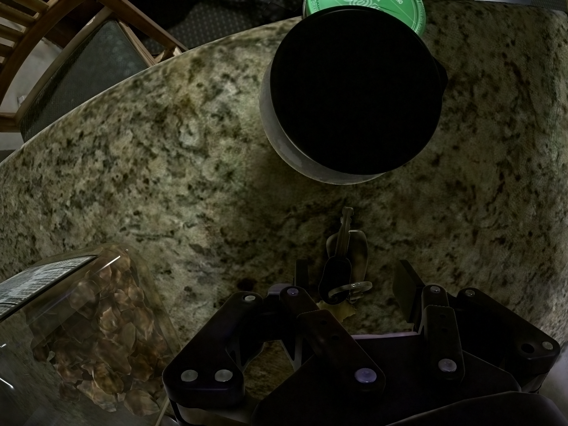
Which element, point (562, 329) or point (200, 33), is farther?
point (200, 33)

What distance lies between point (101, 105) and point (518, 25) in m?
0.311

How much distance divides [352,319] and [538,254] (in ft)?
0.559

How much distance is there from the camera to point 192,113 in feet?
0.520

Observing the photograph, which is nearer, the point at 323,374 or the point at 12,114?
the point at 323,374

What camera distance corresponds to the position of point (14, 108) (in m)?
0.596

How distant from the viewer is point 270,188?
167mm

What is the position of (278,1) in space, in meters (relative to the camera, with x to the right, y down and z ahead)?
(-0.021, -0.874, 0.965)

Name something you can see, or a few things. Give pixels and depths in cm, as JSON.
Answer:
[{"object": "keys", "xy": [353, 270], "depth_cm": 17.3}]

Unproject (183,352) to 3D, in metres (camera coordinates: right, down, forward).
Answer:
(-0.031, 0.043, 0.079)

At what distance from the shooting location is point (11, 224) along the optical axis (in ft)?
0.591

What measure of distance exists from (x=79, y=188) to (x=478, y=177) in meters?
0.278

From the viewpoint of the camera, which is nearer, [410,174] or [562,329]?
[410,174]

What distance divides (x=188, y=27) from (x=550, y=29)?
4.079 ft

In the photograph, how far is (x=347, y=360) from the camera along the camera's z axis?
0.072 meters

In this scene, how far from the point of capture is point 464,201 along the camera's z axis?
0.165m

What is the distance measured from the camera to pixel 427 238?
171 mm

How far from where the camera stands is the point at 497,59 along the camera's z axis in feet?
0.464
